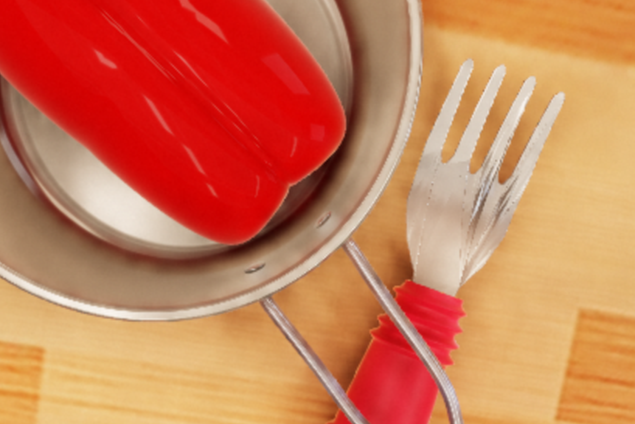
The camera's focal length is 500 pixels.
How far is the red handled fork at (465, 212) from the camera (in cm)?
12.4
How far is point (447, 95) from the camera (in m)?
0.12
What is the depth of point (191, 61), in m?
0.08
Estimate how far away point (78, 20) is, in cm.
7.7
